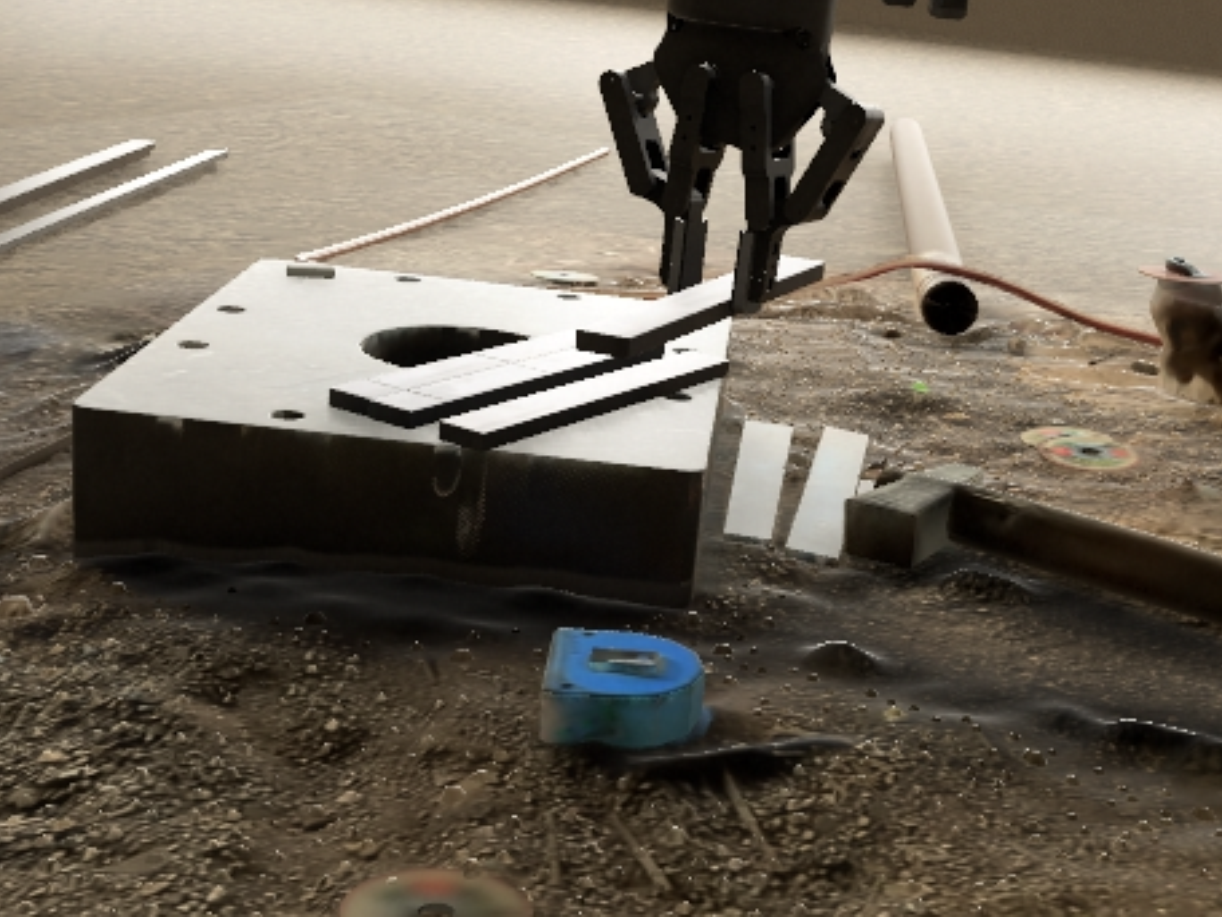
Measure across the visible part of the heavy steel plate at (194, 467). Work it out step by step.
True size ≈ 28.7 cm
Edges: (76, 399), (715, 455)
Size in pixels = √((715 − 76)² + (455 − 399)²) = 641 px
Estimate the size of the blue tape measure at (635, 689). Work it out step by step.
True size ≈ 6.4 cm
Edges: (541, 684), (704, 693)
Size in pixels = √((704 − 541)² + (693 − 684)²) = 163 px
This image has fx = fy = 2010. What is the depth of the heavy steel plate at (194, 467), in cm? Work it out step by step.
Distance = focal length × true size / size in pixels = 2010 × 28.7 / 641 = 90.0 cm
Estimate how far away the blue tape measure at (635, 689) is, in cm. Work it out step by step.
Distance = focal length × true size / size in pixels = 2010 × 6.4 / 163 = 78.9 cm
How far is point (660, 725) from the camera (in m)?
0.756
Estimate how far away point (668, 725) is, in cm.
75.9
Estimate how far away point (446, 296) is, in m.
1.178
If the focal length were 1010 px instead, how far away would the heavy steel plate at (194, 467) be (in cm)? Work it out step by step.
Distance = focal length × true size / size in pixels = 1010 × 28.7 / 641 = 45.2 cm
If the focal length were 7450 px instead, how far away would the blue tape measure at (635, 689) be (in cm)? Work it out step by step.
Distance = focal length × true size / size in pixels = 7450 × 6.4 / 163 = 292.5 cm
